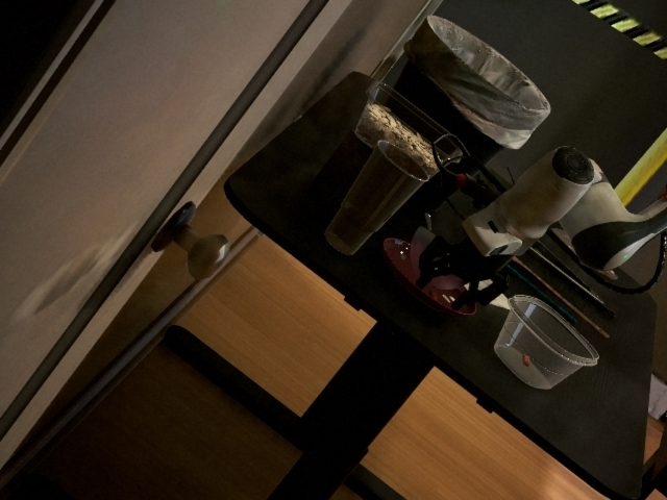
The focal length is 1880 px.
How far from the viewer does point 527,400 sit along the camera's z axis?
114.62 inches

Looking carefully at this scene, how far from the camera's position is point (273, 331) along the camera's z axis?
14.584 feet

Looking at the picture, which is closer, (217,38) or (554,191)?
(217,38)

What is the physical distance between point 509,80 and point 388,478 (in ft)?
3.601

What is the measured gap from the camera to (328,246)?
9.555ft

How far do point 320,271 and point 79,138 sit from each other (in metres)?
1.346

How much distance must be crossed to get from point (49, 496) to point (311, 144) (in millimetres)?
756

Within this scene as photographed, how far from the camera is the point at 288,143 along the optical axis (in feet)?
10.540

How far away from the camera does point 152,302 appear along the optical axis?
3.446m

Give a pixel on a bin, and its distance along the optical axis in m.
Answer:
(465, 57), 3.478 m

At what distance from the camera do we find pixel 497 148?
3.348 metres

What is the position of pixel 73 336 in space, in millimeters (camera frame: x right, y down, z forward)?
(-278, 93, 2006)

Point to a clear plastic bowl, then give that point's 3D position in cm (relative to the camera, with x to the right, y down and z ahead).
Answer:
[521,347], at (29.6, 15.3, 295.3)

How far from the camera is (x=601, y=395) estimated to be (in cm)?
316.9

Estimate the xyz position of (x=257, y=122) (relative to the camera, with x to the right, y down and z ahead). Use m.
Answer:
(-0.081, -0.136, 2.005)

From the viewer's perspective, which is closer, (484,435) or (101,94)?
(101,94)

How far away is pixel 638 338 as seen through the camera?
3.607m

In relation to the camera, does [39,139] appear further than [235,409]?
No

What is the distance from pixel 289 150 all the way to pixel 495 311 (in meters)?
0.444

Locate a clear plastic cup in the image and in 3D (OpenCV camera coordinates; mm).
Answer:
[384, 173], at (77, -116, 2854)
